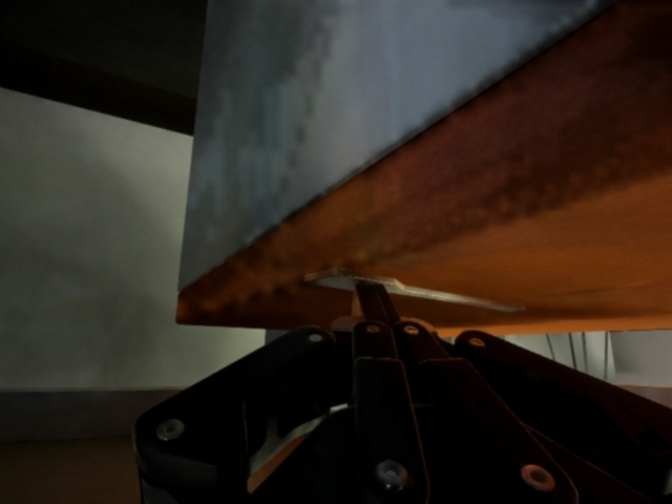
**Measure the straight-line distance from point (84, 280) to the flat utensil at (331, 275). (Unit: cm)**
79.0

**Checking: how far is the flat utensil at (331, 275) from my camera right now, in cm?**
15.2

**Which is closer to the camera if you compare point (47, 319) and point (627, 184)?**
point (627, 184)

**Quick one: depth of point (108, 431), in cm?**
45.1

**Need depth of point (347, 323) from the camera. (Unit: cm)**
13.9

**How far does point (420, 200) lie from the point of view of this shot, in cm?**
12.4

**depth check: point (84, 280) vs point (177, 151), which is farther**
point (177, 151)

